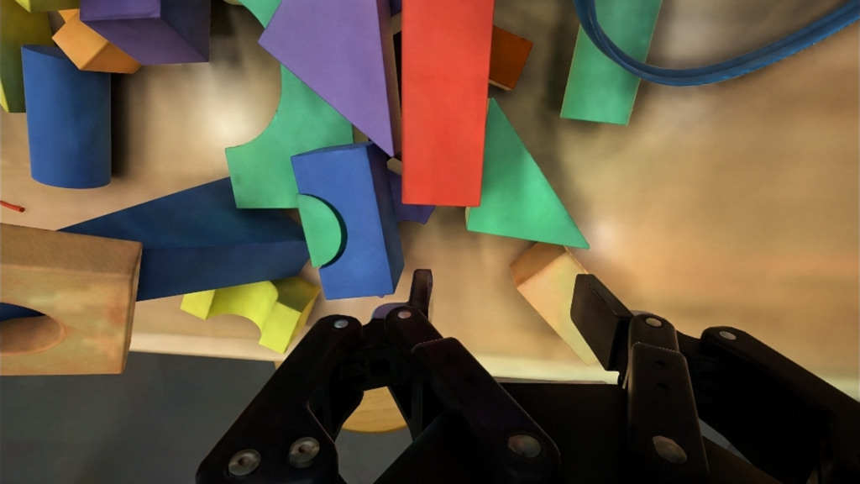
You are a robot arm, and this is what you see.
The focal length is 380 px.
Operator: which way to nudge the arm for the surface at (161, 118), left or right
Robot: left
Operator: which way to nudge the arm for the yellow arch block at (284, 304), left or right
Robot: left
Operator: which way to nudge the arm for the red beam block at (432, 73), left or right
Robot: left
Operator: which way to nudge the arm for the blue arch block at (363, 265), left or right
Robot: left
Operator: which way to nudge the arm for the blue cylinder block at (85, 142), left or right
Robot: left
